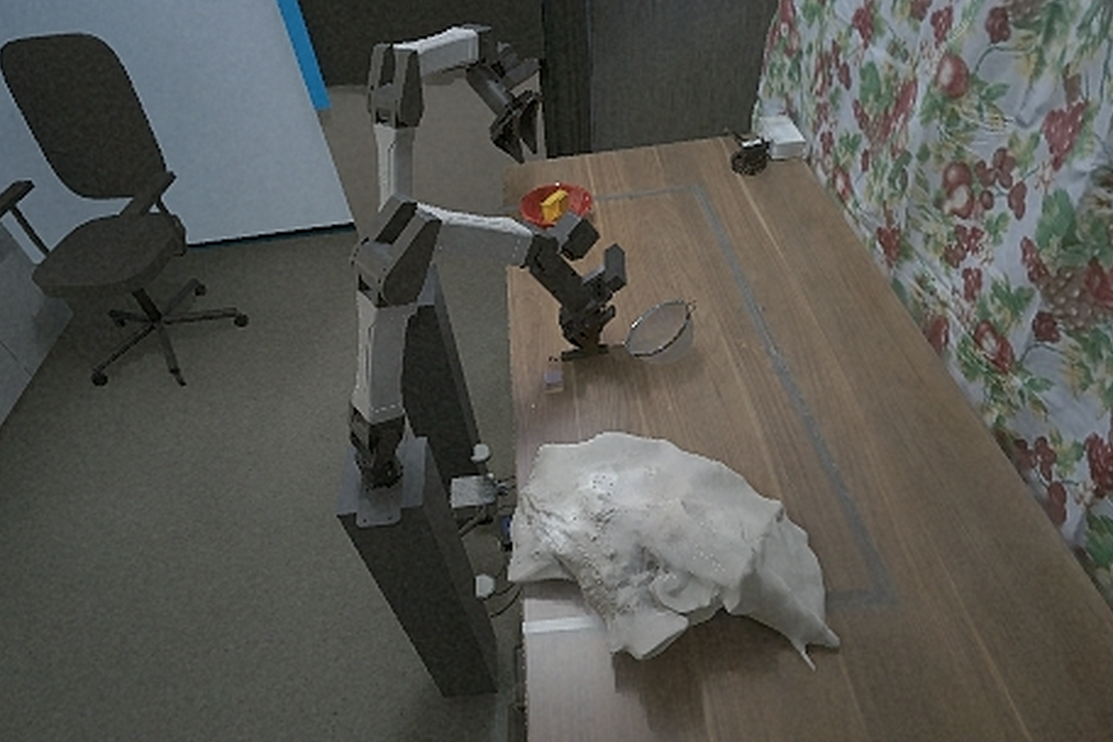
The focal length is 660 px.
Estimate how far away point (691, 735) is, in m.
0.779
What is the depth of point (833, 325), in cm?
120.2
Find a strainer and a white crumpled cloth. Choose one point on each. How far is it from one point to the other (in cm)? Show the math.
Strainer: at (648, 342), depth: about 121.6 cm
White crumpled cloth: at (674, 525), depth: about 83.7 cm
Gap across the image: about 26.7 cm
Depth gap = 121.6 - 83.7 = 37.9 cm
Distance = sqrt(gap across the image^2 + depth gap^2) = sqrt(26.7^2 + 37.9^2) = 46.4 cm
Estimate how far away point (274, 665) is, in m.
1.807
